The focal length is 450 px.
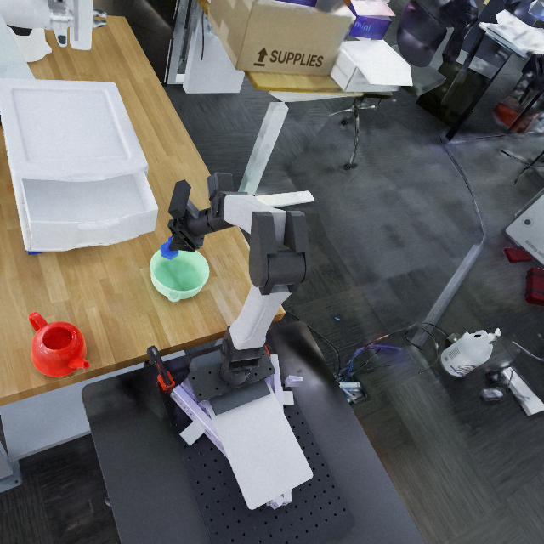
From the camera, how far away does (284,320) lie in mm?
2157

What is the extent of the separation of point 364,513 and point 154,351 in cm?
60.1

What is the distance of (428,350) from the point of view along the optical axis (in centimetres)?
232.5

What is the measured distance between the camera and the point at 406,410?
2.074 metres

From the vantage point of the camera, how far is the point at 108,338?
1086 millimetres

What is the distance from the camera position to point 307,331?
1.264 metres

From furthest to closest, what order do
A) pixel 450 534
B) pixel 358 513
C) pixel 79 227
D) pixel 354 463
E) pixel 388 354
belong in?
pixel 388 354, pixel 450 534, pixel 354 463, pixel 358 513, pixel 79 227

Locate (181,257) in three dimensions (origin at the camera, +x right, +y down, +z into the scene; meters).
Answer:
(-0.254, -0.039, 1.276)

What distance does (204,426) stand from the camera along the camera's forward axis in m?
0.981

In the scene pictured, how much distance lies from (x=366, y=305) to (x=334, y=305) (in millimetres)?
191

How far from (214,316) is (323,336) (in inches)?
41.63

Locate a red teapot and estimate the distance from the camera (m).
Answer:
(62, 346), 1.036 m

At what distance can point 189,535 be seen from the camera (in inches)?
35.21

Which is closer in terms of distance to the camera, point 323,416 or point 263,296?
point 263,296

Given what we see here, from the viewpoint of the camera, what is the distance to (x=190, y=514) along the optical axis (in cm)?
91.5

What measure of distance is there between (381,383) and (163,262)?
1.302 meters

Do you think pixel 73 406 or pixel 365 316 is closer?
pixel 73 406

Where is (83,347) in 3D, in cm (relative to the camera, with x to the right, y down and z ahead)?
(-41.4, 16.5, 99.8)
